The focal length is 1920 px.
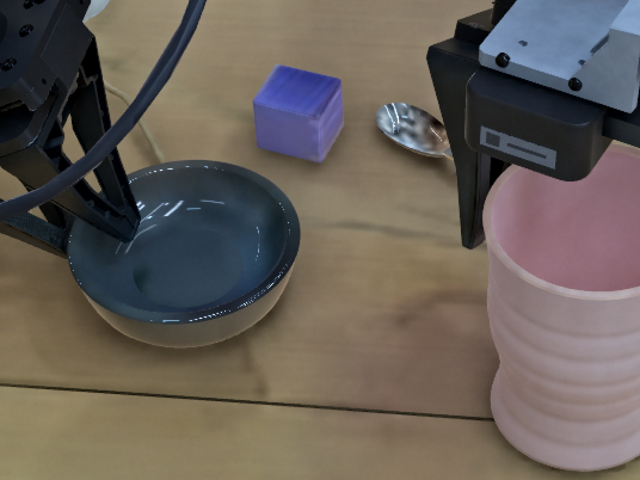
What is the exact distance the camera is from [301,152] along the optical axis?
0.84m

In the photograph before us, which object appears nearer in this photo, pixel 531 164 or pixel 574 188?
pixel 531 164

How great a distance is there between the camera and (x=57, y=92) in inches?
27.59

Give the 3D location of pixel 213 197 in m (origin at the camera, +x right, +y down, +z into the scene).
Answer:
(-0.044, -0.018, 0.795)

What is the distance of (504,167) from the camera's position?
0.70 m

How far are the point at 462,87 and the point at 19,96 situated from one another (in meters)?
0.16

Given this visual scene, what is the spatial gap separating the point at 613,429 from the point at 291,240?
0.15 m

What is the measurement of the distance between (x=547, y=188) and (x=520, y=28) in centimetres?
12.2

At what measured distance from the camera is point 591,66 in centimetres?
56.2

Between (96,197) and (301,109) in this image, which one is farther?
(301,109)

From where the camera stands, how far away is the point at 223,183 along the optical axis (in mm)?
793

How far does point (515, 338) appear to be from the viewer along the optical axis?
0.68 m

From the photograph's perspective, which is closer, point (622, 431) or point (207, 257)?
point (622, 431)

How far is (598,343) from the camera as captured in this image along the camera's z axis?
2.163 feet

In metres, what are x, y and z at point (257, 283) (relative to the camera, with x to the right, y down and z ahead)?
(-0.025, 0.017, 0.764)

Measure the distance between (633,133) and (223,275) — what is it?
24.4 cm

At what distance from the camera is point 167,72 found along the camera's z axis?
2.061 ft
